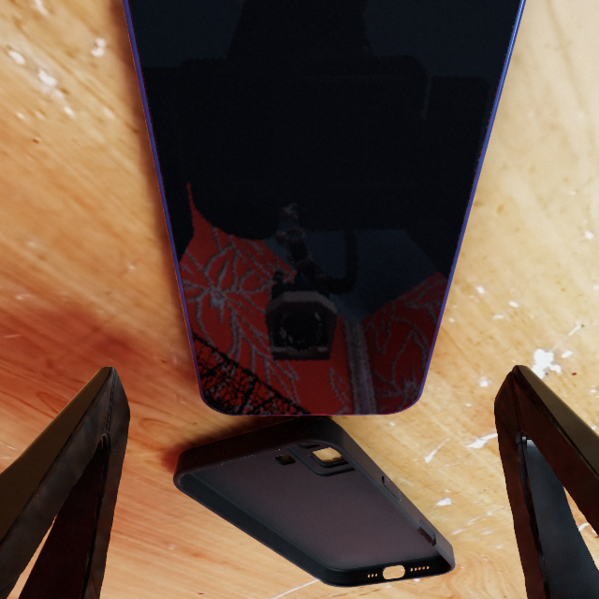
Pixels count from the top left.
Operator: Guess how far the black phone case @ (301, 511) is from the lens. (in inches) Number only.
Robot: 9.6
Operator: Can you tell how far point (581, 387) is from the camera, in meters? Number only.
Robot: 0.185
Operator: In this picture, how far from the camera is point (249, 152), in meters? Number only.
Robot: 0.112
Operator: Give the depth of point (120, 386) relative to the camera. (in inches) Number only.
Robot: 5.0
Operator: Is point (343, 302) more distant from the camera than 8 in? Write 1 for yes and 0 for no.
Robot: 0
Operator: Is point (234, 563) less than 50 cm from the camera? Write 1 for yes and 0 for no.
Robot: 1
